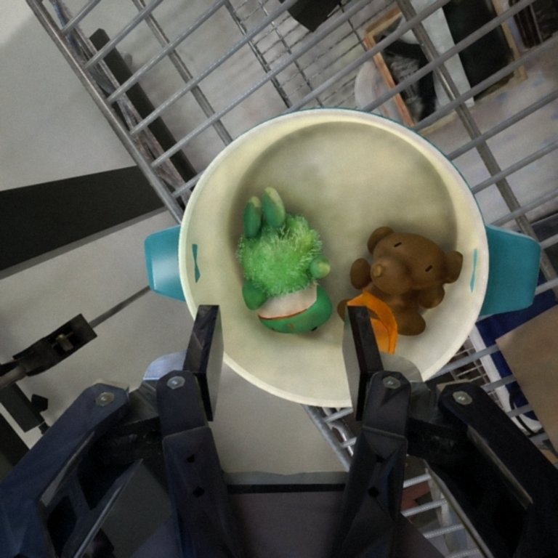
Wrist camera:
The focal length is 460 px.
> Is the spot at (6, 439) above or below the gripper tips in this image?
Below
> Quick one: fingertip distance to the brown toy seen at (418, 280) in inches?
2.8 inches
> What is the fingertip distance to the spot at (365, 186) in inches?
3.5 inches
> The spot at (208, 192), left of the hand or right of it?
Left
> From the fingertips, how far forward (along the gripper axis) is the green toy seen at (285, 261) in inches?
1.8 inches
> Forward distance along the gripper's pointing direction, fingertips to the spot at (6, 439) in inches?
2.4 inches
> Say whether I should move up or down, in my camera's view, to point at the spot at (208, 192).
Up
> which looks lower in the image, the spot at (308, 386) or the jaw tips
The spot at (308, 386)
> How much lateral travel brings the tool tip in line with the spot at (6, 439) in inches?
Left: 7.1 inches
